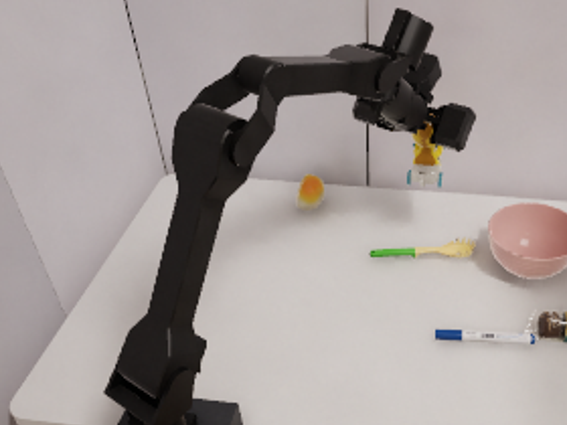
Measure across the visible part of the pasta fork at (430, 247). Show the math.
Real size ~ 17.3 cm
Edge pixels: (372, 250), (475, 246)
Apparent size = sqrt((475 - 372)**2 + (250 - 246)**2) = 103 px
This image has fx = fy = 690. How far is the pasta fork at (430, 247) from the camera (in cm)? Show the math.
Depth = focal length * real size / apparent size = 690 * 17.3 / 103 = 115.9 cm
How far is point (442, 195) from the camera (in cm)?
129.2
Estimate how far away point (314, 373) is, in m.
0.972
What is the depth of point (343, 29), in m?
1.125
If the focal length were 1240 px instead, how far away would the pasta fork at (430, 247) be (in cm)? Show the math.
Depth = focal length * real size / apparent size = 1240 * 17.3 / 103 = 208.3 cm
